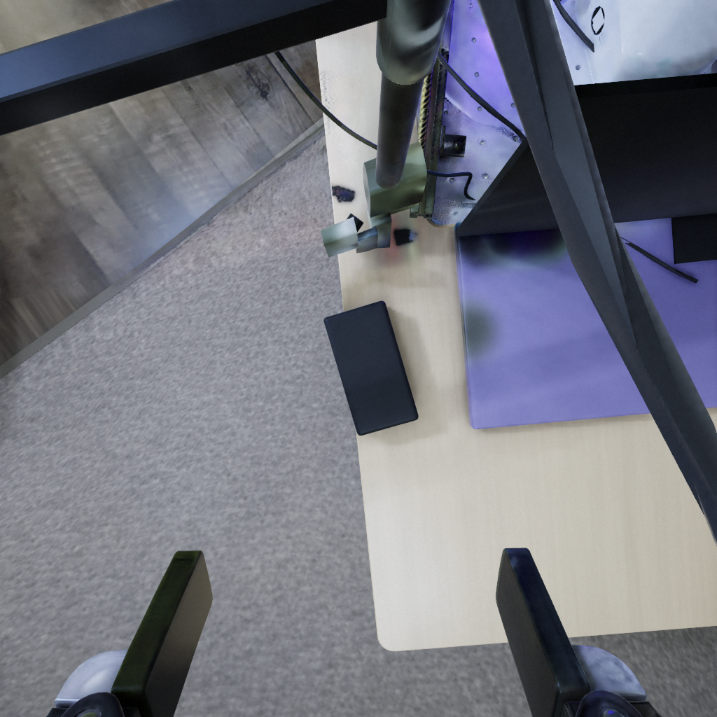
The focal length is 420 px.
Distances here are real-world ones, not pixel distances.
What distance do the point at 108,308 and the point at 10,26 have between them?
0.87 meters

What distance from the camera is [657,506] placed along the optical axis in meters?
0.54

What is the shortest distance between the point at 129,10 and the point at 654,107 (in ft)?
5.15

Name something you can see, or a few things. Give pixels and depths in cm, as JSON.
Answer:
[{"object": "black rectangular box", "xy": [360, 345], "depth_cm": 48.8}]

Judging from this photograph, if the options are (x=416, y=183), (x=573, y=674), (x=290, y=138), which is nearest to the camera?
(x=573, y=674)

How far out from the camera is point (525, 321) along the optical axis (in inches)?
19.89

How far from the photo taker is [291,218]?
4.136ft

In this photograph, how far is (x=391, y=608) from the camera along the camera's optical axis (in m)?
0.55

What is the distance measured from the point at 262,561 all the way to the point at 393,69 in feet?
4.52

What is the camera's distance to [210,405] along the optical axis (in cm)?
129.3

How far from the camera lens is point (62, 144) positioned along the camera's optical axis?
126.3 centimetres

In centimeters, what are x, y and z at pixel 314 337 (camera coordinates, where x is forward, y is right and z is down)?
(127.8, -13.4, -6.2)

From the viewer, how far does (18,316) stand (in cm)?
129.2

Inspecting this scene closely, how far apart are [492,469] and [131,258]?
1.21 meters

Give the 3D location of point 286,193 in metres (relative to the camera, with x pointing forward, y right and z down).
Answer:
(1.259, -0.215, -0.489)

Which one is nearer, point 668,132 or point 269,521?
point 668,132

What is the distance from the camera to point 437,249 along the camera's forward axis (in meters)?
0.53

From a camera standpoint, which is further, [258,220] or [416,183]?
[258,220]
